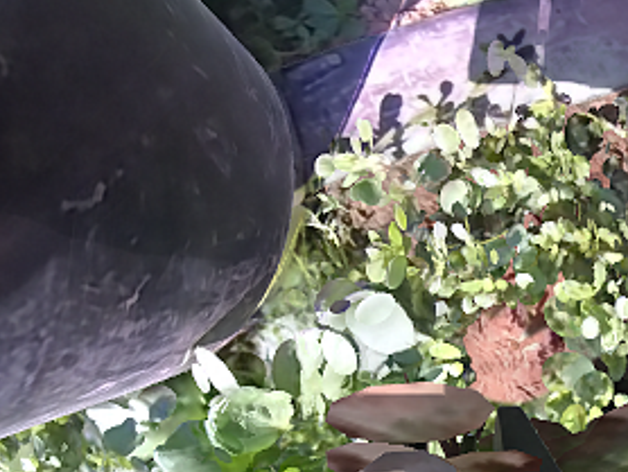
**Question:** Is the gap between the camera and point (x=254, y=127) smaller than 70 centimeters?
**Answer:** yes

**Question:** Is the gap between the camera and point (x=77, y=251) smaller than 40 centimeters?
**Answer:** yes

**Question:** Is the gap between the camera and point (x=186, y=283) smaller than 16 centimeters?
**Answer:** no

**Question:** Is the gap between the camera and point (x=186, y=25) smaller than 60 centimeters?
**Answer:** yes

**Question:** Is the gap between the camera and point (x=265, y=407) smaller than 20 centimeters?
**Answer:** no

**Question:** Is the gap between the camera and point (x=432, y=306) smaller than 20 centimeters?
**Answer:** no

